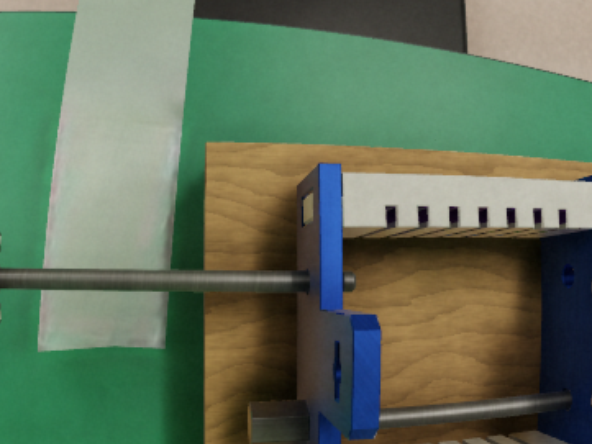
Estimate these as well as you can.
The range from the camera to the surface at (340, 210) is 15 cm.
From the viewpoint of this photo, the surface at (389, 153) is 19 cm away.
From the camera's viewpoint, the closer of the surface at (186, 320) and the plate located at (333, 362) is the plate located at (333, 362).
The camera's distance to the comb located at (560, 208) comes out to 16 cm.
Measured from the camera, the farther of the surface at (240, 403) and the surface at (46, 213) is the surface at (46, 213).
